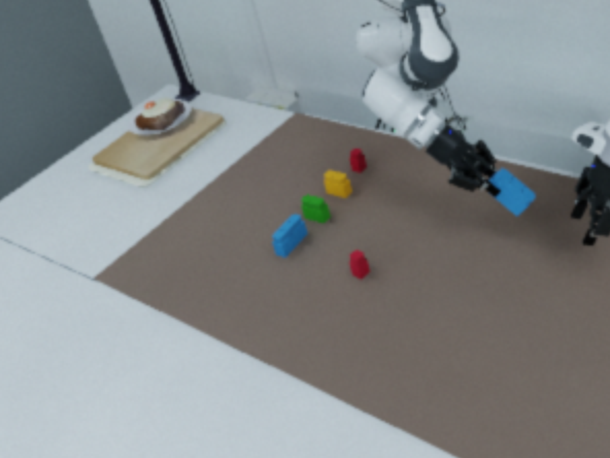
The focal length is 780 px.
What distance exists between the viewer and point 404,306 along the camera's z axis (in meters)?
1.606

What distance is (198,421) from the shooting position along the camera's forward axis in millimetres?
1501

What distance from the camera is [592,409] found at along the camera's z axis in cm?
131.4

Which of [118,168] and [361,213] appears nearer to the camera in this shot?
[361,213]

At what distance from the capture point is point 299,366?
1.546 meters

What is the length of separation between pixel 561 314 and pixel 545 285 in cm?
8.6

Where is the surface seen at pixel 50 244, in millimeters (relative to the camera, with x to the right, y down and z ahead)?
(-668, 40, 2083)

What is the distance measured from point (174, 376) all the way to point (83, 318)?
0.332 m

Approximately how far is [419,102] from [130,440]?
2.860 feet

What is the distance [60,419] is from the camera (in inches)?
62.55

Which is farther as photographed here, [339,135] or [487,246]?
[339,135]

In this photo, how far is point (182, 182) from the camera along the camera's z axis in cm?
217.5

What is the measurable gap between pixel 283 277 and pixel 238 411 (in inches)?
14.41

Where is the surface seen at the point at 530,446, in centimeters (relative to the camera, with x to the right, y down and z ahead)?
(37.7, 36.3, 128.8)

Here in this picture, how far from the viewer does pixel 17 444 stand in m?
1.565

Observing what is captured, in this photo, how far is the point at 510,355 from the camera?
4.736 ft

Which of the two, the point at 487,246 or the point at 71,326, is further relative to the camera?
the point at 71,326
